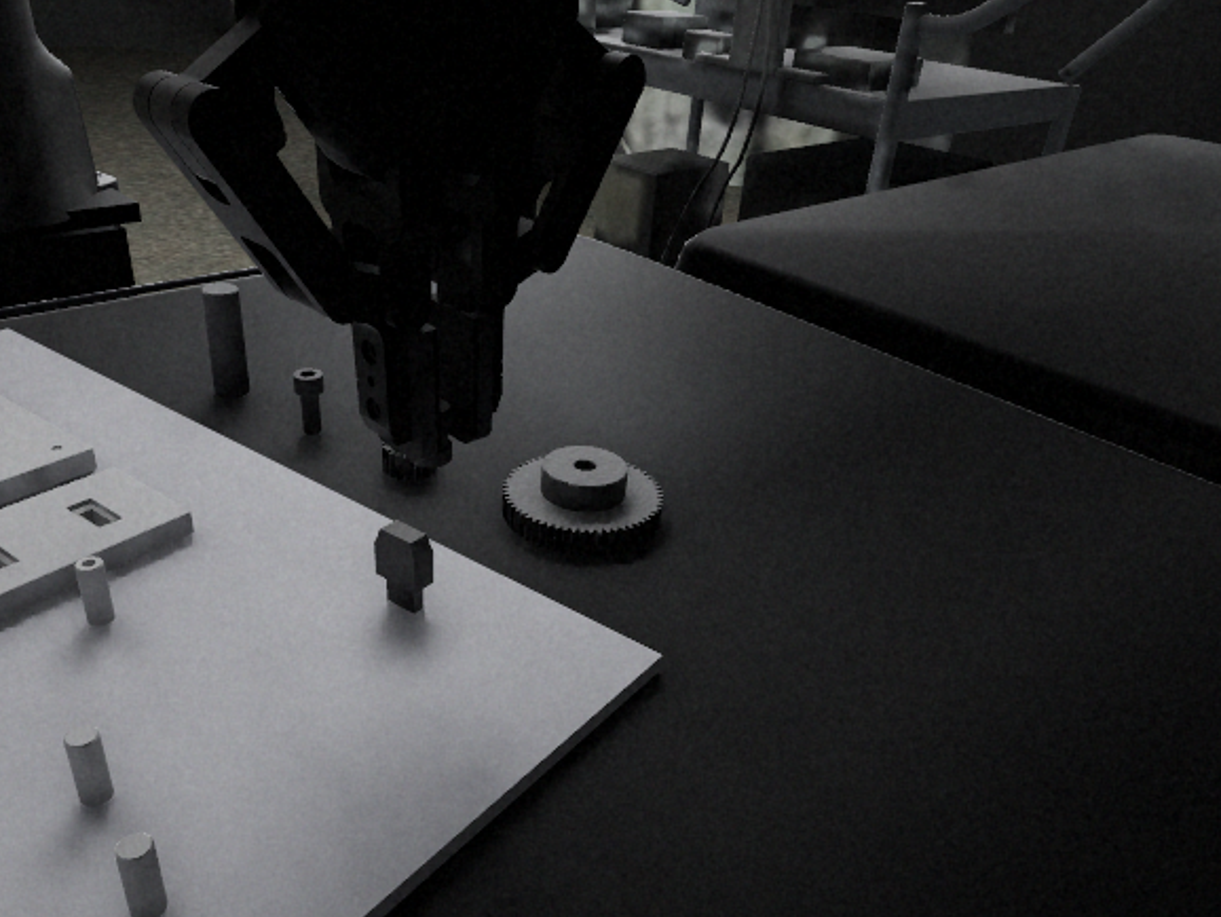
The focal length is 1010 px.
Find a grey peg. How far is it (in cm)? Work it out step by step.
Location: (229, 311)
Edges: (218, 283), (233, 397)
Size in the image = sqrt((233 - 218)^2 + (397 - 283)^2) = 115 px
Actual size: about 5.0 cm
Depth = focal length * actual size / size in the image = 1010 * 5.0 / 115 = 43.9 cm
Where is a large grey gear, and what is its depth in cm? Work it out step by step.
Location: (571, 512)
Edges: (503, 500), (663, 500)
Size in the image = 663 - 503 = 160 px
Actual size: about 6.1 cm
Depth = focal length * actual size / size in the image = 1010 * 6.1 / 160 = 38.5 cm
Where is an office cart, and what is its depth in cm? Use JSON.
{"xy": [943, 102], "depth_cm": 121.6}
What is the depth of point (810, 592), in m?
0.359
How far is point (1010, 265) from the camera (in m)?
0.867
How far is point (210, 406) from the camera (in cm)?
45.4
